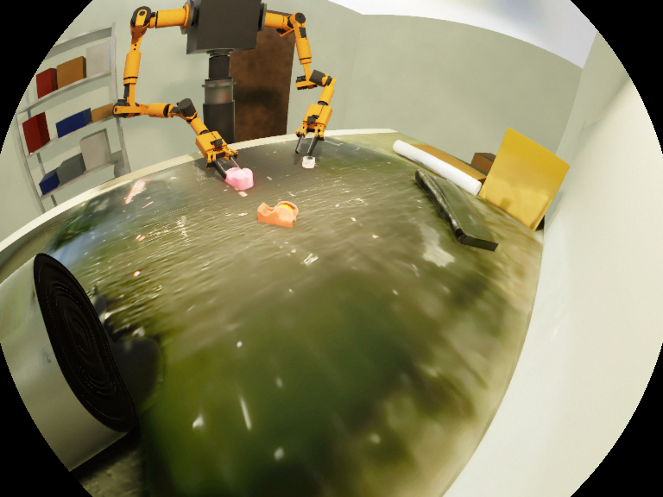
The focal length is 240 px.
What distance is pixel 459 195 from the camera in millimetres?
774

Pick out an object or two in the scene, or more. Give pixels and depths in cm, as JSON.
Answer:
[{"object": "pink tape dispenser", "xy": [243, 184], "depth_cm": 63.3}, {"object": "cardboard box", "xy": [519, 195], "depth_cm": 77.1}, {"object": "long white cylinder", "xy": [421, 155], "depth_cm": 102.6}]

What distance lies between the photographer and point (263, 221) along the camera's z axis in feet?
1.774

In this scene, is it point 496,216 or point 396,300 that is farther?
point 496,216

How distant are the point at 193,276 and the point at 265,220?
214 millimetres

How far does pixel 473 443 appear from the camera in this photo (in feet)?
0.729

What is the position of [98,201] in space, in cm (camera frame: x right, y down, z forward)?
(-79.9, -16.2, 52.4)

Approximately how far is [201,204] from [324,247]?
36.2cm

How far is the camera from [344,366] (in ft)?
1.040

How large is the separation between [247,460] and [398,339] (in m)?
0.291

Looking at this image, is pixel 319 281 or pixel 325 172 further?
pixel 325 172

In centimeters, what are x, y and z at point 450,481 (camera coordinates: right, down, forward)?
(16.2, 31.8, 18.2)

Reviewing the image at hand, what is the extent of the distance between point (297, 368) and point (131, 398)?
0.862 ft

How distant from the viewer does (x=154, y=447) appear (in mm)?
167

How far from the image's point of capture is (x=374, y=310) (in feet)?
1.315

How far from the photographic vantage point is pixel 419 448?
22.6cm

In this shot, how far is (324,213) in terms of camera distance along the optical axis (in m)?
0.605

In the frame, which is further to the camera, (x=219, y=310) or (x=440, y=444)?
(x=219, y=310)
